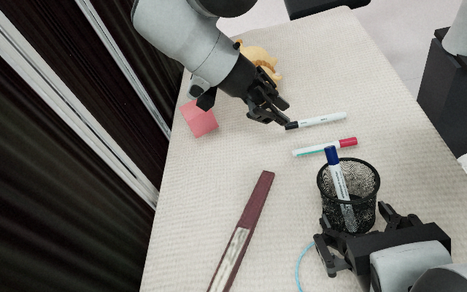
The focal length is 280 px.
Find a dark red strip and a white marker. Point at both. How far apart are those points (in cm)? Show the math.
Dark red strip: at (220, 275), depth ≈ 47.6 cm
White marker: at (298, 151), depth ≈ 60.2 cm
Offset in the image plane ≈ 26.4 cm
Depth offset = 60.2 − 47.6 = 12.6 cm
Straight-line distance = √(offset in the image plane² + depth offset²) = √(26.4² + 12.6²) = 29.3 cm
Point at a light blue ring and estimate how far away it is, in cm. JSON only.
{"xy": [298, 280], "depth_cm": 44.7}
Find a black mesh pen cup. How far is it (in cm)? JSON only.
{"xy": [363, 211], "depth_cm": 40.9}
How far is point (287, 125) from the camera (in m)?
0.659
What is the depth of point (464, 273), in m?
0.174
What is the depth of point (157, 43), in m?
0.439
